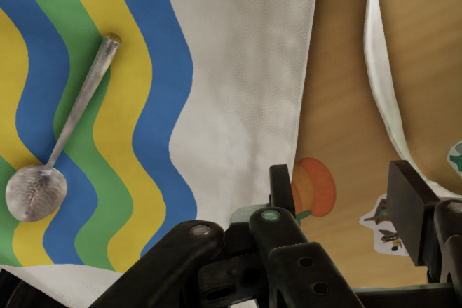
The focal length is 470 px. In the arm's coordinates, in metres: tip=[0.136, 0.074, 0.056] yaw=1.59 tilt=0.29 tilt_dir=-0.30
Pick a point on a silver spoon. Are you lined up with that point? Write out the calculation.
Silver spoon: pixel (25, 191)
Spot straight below the gripper: (327, 55)
Gap right in the picture ≈ -0.196 m
Gap up in the picture ≈ -0.096 m
Picture right, in the arm's axes = (cos(yaw), sin(yaw)) = (cos(1.59), sin(1.59)) = (-0.019, 1.000)
Picture up, in the arm's axes = (-sin(yaw), cos(yaw)) = (-1.000, -0.019)
Move = gap right · picture right + gap up · picture up = -0.196 · (-0.019, 1.000) + (-0.096) · (-1.000, -0.019) = (0.100, -0.194) m
Target = tip + move = (0.136, 0.074) + (0.100, -0.194) = (0.236, -0.120) m
Length of the move = √(0.100² + (-0.194)²) = 0.218 m
Lined up (within 0.02 m)? 0.218 ≥ 0.02, so no
